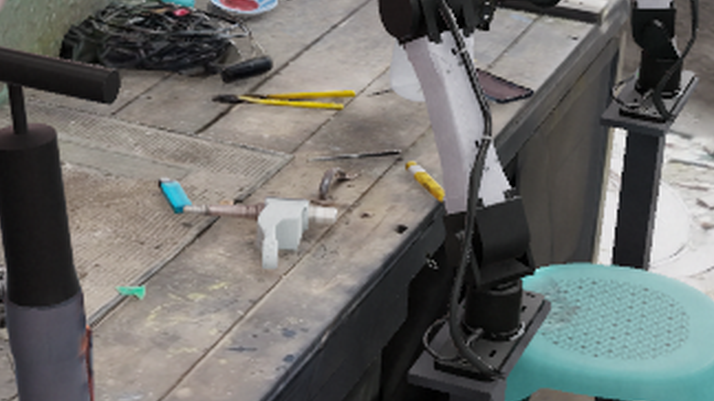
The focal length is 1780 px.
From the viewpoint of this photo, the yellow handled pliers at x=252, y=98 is 2.56 m away.
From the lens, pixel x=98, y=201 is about 2.24 m away.
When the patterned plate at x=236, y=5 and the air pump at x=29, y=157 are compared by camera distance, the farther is the patterned plate.
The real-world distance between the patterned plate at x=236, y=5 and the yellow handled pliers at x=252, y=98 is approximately 0.39 m.
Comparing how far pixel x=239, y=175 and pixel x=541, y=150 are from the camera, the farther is pixel x=541, y=150.
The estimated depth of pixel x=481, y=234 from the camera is 1.91 m.
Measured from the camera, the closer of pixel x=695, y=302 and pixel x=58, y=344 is pixel x=58, y=344.
